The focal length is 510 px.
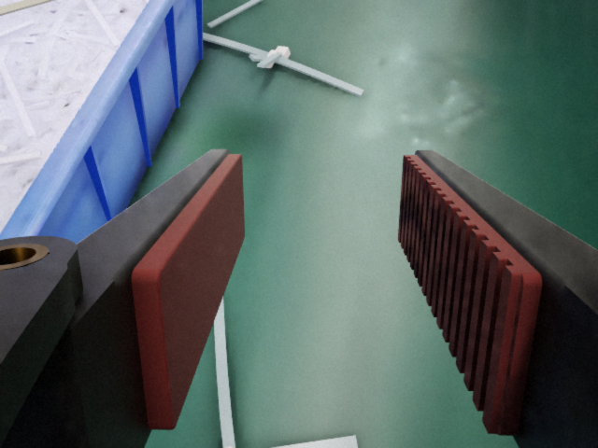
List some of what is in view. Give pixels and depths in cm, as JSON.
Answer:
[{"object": "thin white strip", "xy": [27, 155], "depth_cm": 21.8}, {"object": "pale grey rod", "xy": [245, 7], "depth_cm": 36.7}]

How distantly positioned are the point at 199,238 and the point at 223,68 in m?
0.28

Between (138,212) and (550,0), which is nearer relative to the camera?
(138,212)

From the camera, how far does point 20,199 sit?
0.21 m

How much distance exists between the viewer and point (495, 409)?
6.0 centimetres

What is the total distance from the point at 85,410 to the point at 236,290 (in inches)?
7.77

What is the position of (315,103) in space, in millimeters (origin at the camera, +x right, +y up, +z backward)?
(10, 75, -313)

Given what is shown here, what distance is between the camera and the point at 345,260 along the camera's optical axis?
0.25 m

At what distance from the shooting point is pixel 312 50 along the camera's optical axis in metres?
0.34

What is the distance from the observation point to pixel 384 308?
23.5 centimetres

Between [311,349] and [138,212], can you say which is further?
[311,349]

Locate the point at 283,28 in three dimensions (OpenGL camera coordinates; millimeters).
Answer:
(-11, 138, -356)

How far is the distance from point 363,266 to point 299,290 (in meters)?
0.03

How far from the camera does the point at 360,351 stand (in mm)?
223

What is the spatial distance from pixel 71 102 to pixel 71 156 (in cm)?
7.5

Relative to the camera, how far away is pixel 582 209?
0.27 metres

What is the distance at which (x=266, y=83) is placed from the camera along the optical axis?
323 mm
